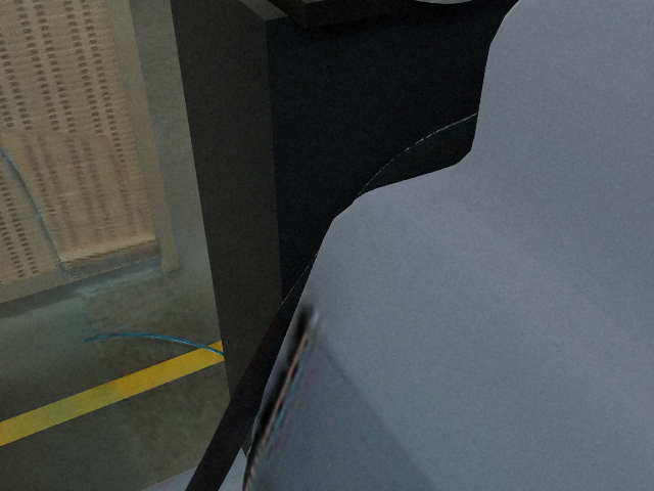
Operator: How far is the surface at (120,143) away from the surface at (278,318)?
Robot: 0.930 metres
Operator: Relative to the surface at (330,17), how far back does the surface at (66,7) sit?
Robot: 0.730 metres
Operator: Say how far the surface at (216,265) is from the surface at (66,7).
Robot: 0.703 metres
